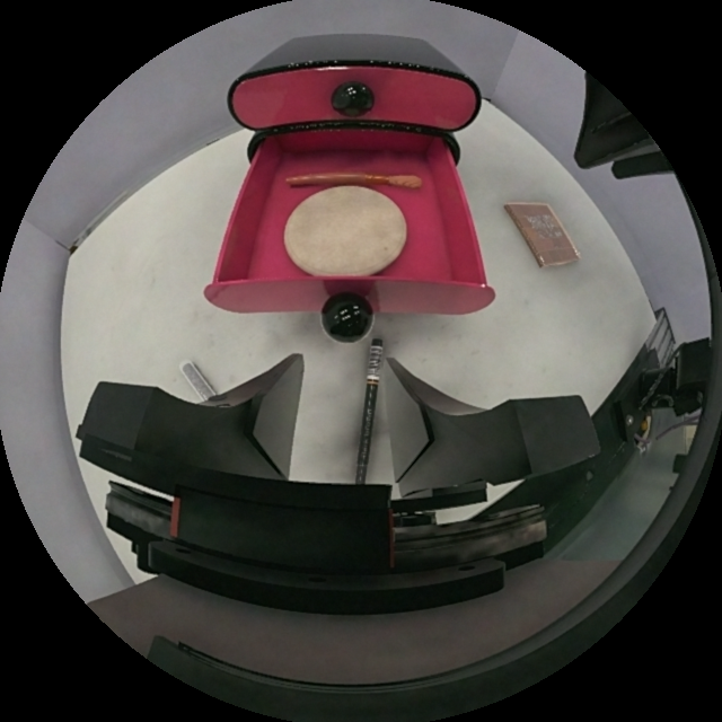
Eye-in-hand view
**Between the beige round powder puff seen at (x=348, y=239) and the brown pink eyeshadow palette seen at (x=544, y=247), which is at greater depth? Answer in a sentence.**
In this photo, of the beige round powder puff seen at (x=348, y=239) and the brown pink eyeshadow palette seen at (x=544, y=247), the more distant one is the brown pink eyeshadow palette.

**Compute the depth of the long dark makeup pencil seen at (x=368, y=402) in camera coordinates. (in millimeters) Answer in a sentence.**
As far as I can tell, the long dark makeup pencil seen at (x=368, y=402) is 219 millimetres from the camera.

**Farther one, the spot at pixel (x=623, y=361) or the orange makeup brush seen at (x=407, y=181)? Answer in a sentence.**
Looking at the spot at pixel (x=623, y=361) and the orange makeup brush seen at (x=407, y=181), the one further back is the spot at pixel (x=623, y=361).

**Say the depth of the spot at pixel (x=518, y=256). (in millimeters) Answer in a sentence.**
Seen from the camera, the spot at pixel (x=518, y=256) lies at a depth of 262 millimetres.

